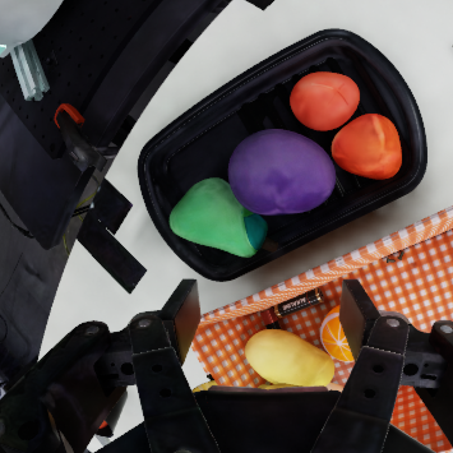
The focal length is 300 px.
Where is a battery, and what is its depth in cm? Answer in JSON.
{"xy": [297, 300], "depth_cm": 27.8}
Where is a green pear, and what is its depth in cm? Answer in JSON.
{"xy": [209, 198], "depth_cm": 22.5}
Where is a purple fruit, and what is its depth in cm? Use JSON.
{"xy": [295, 160], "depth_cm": 19.4}
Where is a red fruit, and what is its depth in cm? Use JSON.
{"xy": [366, 143], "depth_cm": 19.0}
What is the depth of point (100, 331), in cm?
8.3
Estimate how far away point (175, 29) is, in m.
0.223
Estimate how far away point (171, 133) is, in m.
0.233
